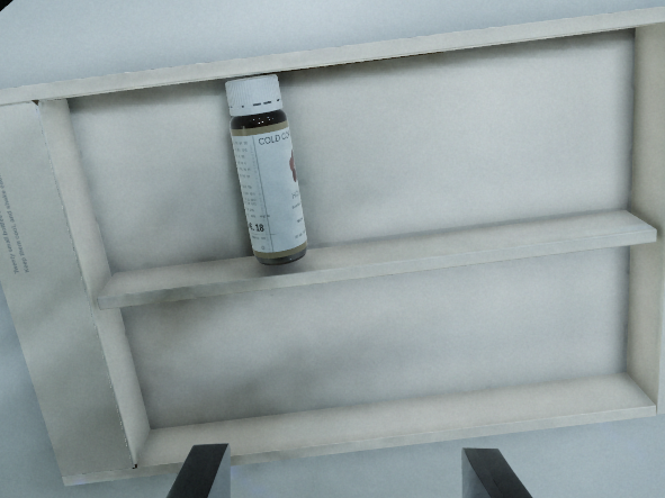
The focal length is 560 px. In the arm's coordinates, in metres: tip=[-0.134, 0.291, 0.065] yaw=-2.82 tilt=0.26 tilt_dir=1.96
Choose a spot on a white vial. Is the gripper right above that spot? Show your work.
White vial: at (266, 210)
Spot straight below the gripper: (326, 241)
Error right in the image: about -0.025 m
Error up in the image: about 0.022 m
Image right, in the arm's axes = (cos(yaw), sin(yaw)) = (cos(-2.82), sin(-2.82)) = (-0.949, -0.316)
Image up, in the arm's axes = (-sin(yaw), cos(yaw)) = (0.316, -0.949)
Move = error right * image right + error up * image up = -0.025 * (-0.949, -0.316) + 0.022 * (0.316, -0.949) = (0.031, -0.013) m
Goal = tip + move = (-0.134, 0.291) + (0.031, -0.013) = (-0.103, 0.278) m
Distance to move = sqrt(0.031^2 + (-0.013)^2) = 0.034 m
Lined up (within 0.02 m)? 0.034 >= 0.02, so no
